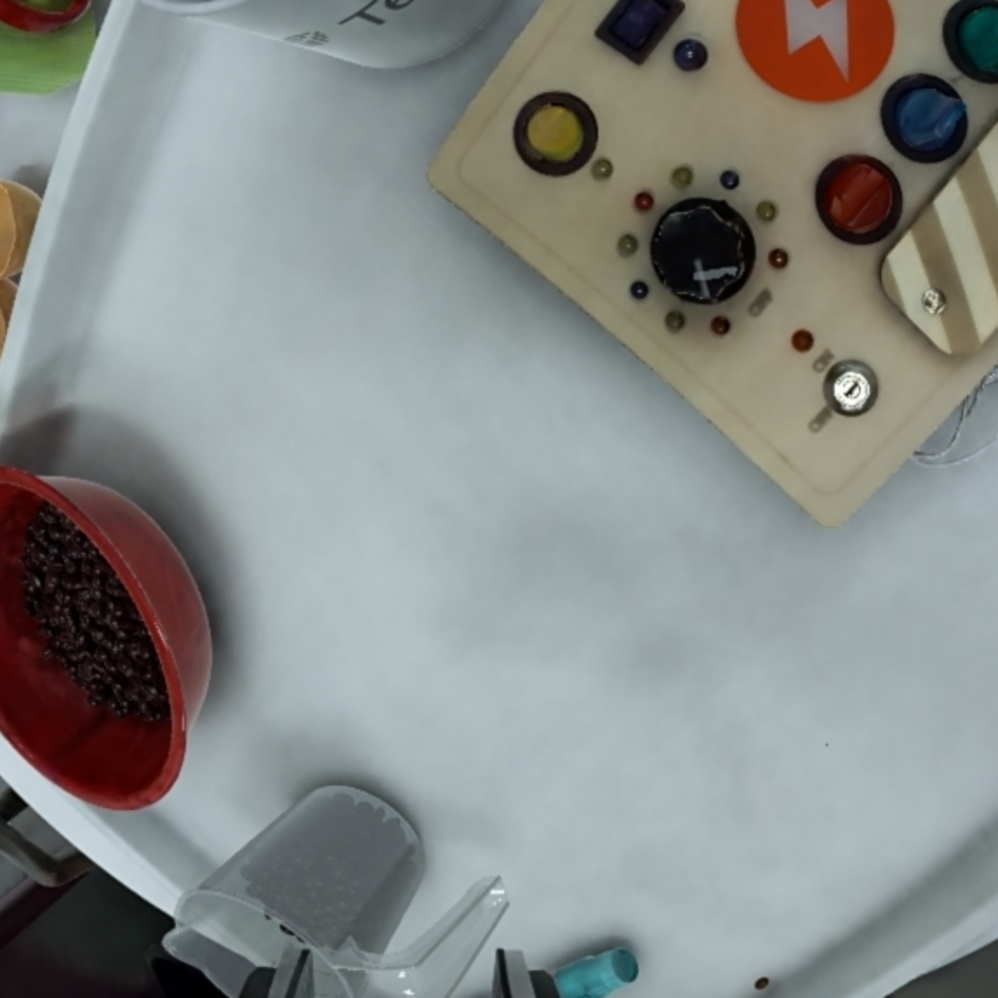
- Does the red bowl at (54,717) appear on the right-hand side relative to the gripper? (Y/N)
- N
- right shift needed to reach the clear measuring jug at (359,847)? (Y/N)
- N
- how much to move the arm left or right and up or down so it lines up with the spot at pixel (326,212)
Answer in centimetres. Tell me briefly.
- Adjust 2.7 cm to the left and 22.1 cm up.
- How far must I translate sideways so my jaws align with the spot at pixel (235,762) (centimetres)? Tell me briefly.
- Close to 8.3 cm to the left.
- Along the approach axis, how far is the red bowl at (54,717) ahead of the jaws (centimetres)? Tell me briefly.
- 19.6 cm more.
- how much to nudge the hand left or right for the spot at pixel (555,856)
Answer in centimetres. Tell me briefly.
- My estimate is 6.0 cm to the right.
